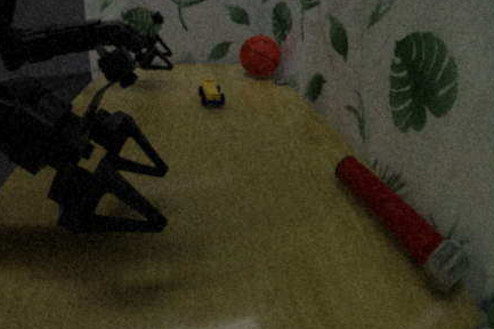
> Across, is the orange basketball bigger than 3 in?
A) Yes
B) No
A
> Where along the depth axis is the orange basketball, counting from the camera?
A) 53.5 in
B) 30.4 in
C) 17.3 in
B
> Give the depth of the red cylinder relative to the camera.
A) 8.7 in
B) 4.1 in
A
